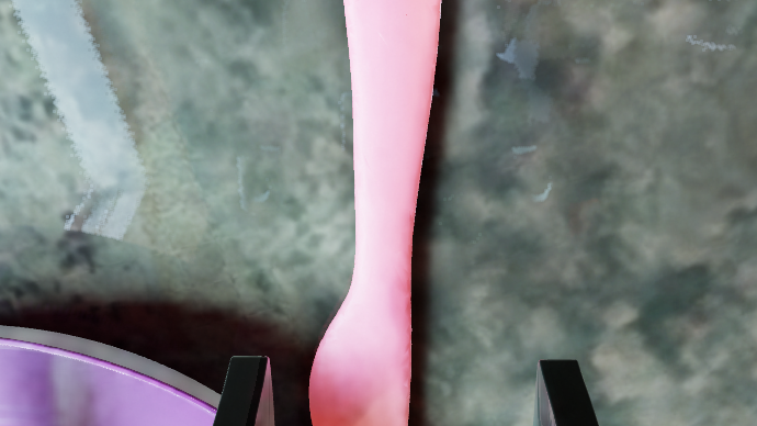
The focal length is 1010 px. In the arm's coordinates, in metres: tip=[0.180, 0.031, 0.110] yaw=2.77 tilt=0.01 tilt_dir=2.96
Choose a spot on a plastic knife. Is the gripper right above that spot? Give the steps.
Plastic knife: at (384, 20)
Where the gripper would land: (402, 315)
Gap right in the image ≈ -0.005 m
Gap up in the image ≈ 0.062 m
Image right, in the arm's axes = (cos(yaw), sin(yaw)) = (cos(2.77), sin(2.77)) = (-0.932, 0.363)
Image up, in the arm's axes = (-sin(yaw), cos(yaw)) = (-0.363, -0.932)
Move = gap right · image right + gap up · image up = -0.005 · (-0.932, 0.363) + 0.062 · (-0.363, -0.932) = (-0.018, -0.060) m
Target = tip + move = (0.180, 0.031) + (-0.018, -0.060) = (0.162, -0.029) m
Distance to move = √((-0.018)² + (-0.060)²) = 0.063 m
Lined up (within 0.02 m)? 0.063 ≥ 0.02, so no
